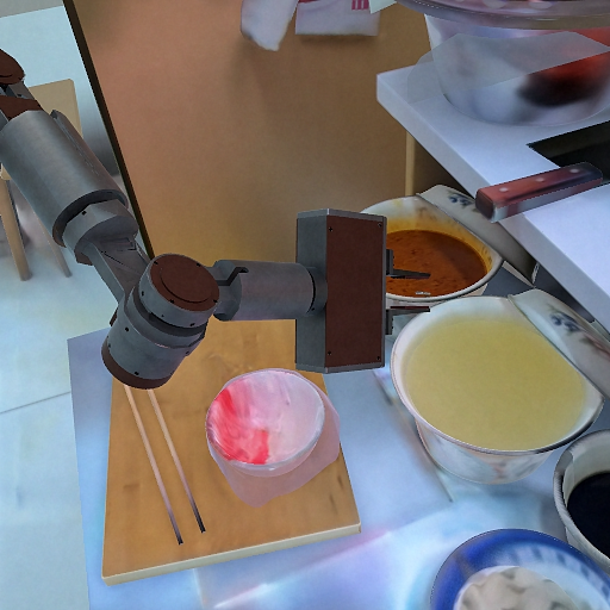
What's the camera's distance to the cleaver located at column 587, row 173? approx. 61.3 cm
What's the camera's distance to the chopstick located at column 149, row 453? approx. 75.6 cm
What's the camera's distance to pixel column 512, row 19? approx. 56.4 cm
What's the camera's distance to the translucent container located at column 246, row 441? approx. 73.9 cm
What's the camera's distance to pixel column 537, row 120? approx. 70.9 cm
